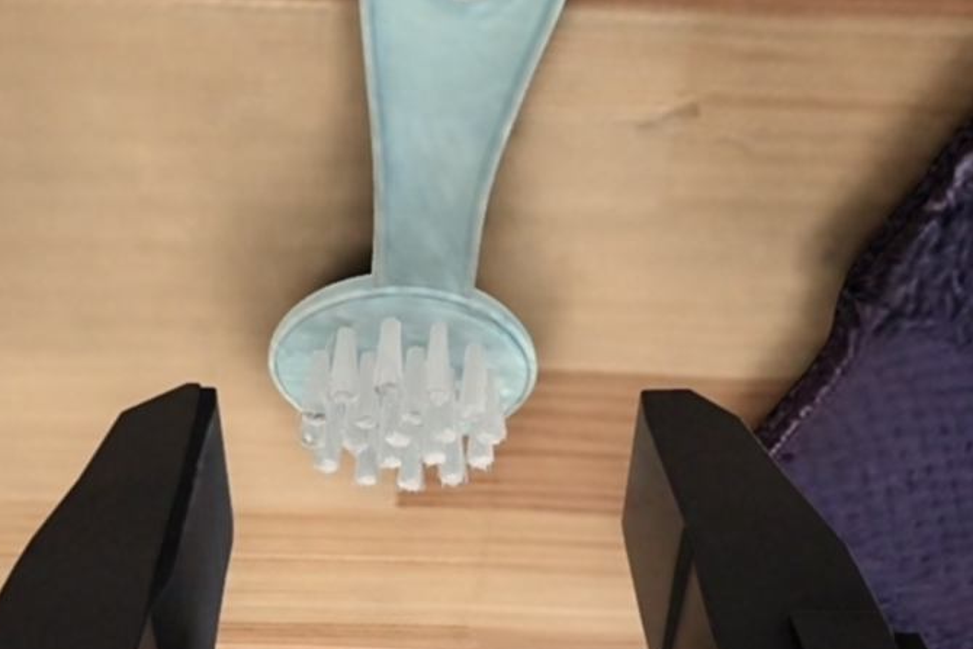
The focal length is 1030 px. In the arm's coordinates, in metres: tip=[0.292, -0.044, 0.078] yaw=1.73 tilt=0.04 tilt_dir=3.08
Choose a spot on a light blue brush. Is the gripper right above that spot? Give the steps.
Light blue brush: at (421, 382)
Where the gripper would land: (432, 365)
Error right in the picture ≈ -0.002 m
Error up in the picture ≈ 0.002 m
Picture right, in the arm's axes = (cos(yaw), sin(yaw)) = (cos(1.73), sin(1.73)) = (-0.159, 0.987)
Picture up, in the arm's axes = (-sin(yaw), cos(yaw)) = (-0.987, -0.159)
Move = error right × picture right + error up × picture up = -0.002 × (-0.159, 0.987) + 0.002 × (-0.987, -0.159) = (-0.002, -0.002) m
Goal = tip + move = (0.292, -0.044) + (-0.002, -0.002) = (0.290, -0.046) m
Distance to move = √((-0.002)² + (-0.002)²) = 0.003 m
Lined up (within 0.02 m)? 0.003 < 0.02, so yes
